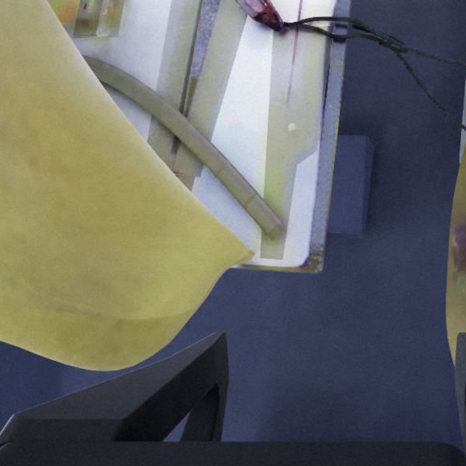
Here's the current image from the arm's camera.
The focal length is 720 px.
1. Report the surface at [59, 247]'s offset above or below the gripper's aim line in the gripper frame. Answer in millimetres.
down: 43
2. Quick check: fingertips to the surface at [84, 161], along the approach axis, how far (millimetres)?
201
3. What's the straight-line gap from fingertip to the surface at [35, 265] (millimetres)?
208
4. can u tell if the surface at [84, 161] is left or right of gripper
left
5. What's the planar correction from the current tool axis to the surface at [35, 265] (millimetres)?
left: 143, down: 46
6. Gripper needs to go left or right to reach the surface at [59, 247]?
left
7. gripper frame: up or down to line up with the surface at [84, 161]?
down
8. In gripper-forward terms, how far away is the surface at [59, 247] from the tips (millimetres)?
158
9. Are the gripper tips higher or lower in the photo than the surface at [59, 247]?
lower
